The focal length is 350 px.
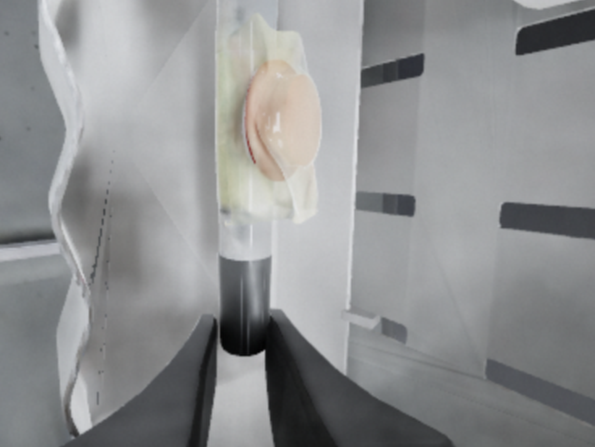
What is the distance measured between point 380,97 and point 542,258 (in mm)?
59

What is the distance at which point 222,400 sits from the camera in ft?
0.420

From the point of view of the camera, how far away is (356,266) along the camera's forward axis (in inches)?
4.85

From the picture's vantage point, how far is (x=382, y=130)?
111 mm

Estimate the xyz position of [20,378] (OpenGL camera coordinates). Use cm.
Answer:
(-47.6, -26.3, -54.2)

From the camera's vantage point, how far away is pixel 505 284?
9.3 centimetres

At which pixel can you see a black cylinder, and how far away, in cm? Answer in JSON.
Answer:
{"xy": [236, 308], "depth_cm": 9.8}

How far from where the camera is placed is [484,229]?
9.4 cm

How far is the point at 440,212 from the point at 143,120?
93 millimetres

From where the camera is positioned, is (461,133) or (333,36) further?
(333,36)

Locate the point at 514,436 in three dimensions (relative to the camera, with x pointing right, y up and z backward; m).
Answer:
(0.051, -0.051, -0.095)

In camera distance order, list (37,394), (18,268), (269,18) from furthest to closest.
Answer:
(37,394), (18,268), (269,18)

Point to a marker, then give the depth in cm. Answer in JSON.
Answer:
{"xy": [254, 115], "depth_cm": 7.2}

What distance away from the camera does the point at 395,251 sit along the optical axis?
0.112 meters

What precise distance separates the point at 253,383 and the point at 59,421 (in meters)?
0.689

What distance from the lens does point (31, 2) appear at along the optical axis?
1.589 ft

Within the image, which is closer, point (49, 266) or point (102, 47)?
point (102, 47)

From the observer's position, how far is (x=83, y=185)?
0.094m

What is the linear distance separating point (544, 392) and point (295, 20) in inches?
47.28
